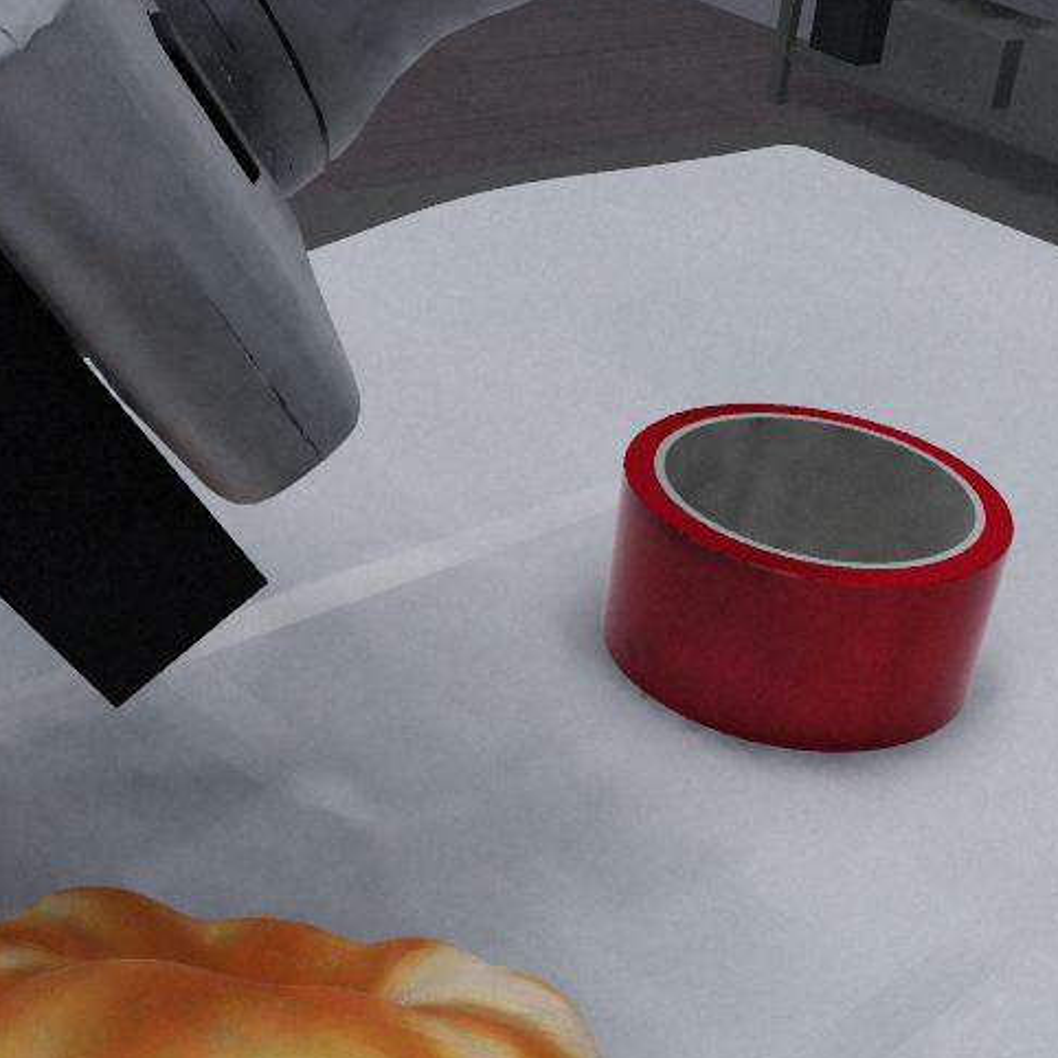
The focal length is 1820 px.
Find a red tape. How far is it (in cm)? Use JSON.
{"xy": [745, 552], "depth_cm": 40.5}
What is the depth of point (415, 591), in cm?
45.9
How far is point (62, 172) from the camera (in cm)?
18.0
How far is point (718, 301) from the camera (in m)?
0.66
